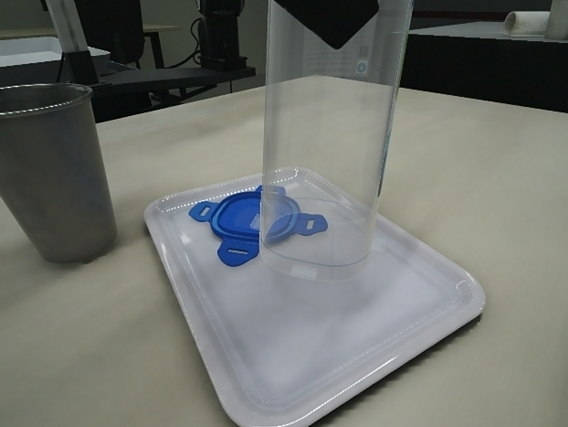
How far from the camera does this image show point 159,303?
237mm

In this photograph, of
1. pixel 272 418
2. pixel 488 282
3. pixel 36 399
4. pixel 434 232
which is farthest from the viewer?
pixel 434 232

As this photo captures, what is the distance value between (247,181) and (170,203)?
3.40 inches

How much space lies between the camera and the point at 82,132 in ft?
0.766

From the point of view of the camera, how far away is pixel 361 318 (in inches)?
8.72

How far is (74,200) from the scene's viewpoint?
0.244 m

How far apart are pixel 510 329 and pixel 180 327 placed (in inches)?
8.52

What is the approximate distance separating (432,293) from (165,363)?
0.607ft

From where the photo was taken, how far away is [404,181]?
39.6 cm

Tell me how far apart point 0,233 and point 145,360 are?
0.221 m

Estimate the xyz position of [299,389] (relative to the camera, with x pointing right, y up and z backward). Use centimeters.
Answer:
(0.9, -9.6, -18.1)

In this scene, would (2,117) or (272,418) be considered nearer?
(272,418)

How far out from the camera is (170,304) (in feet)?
0.771

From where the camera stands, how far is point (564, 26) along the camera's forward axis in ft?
2.291

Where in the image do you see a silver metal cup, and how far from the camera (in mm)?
[42, 151], 216 mm

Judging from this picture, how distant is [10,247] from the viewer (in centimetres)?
29.0

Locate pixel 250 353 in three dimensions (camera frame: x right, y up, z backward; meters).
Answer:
(-0.020, -0.084, -0.200)

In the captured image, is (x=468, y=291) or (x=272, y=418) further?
(x=468, y=291)
